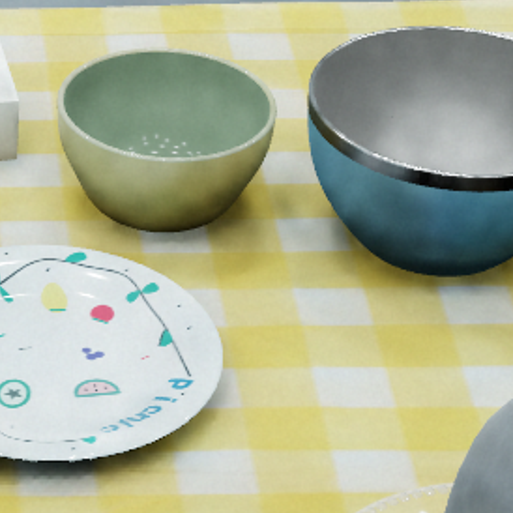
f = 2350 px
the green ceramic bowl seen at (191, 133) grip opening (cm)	8.9
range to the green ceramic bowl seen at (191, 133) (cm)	105.2
